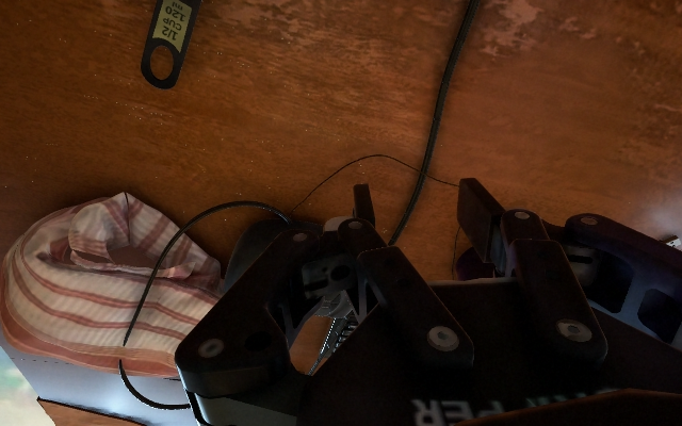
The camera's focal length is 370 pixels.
which of the spot at (503,60) and the long black cable at (427,158) does the camera see from farther away the long black cable at (427,158)
which of the black measuring cup at (172,23) and the spot at (342,346) does the camera see from farther away the black measuring cup at (172,23)
which of the spot at (9,51) and the spot at (512,230) does the camera see from farther away the spot at (9,51)
